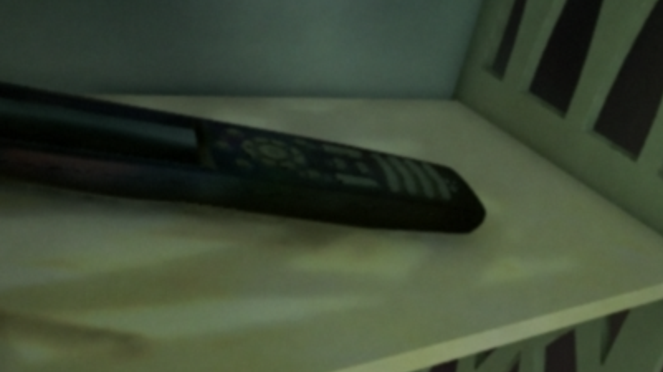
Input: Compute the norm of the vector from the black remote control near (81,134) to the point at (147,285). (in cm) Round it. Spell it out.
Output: eight centimetres
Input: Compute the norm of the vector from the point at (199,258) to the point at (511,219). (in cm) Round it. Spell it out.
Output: eighteen centimetres
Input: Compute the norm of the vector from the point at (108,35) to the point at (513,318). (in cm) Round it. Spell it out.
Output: twenty-five centimetres
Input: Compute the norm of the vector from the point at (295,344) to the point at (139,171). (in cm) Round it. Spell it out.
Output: nine centimetres
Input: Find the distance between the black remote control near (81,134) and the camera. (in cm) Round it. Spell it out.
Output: thirty-three centimetres
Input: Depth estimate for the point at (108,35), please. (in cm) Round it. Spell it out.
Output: forty-two centimetres
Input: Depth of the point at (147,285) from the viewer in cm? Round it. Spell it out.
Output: twenty-nine centimetres
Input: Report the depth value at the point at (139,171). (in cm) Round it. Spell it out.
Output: thirty-one centimetres
